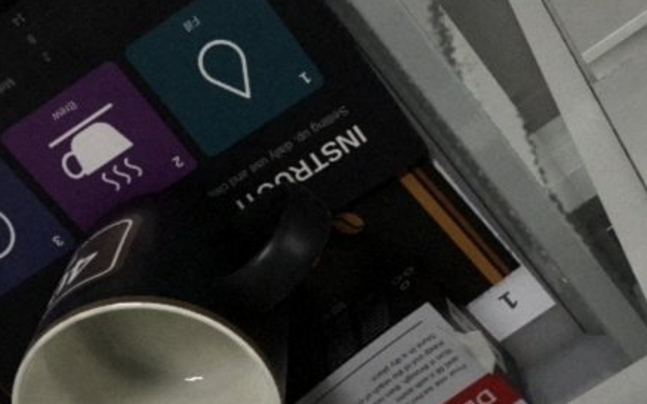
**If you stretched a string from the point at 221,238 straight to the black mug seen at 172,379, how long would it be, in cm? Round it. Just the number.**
8

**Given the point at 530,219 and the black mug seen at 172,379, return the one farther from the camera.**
black mug seen at 172,379

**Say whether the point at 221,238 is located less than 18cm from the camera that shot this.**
nope

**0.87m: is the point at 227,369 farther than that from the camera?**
nope

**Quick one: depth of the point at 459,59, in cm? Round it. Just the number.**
41

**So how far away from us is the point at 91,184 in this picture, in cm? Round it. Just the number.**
46

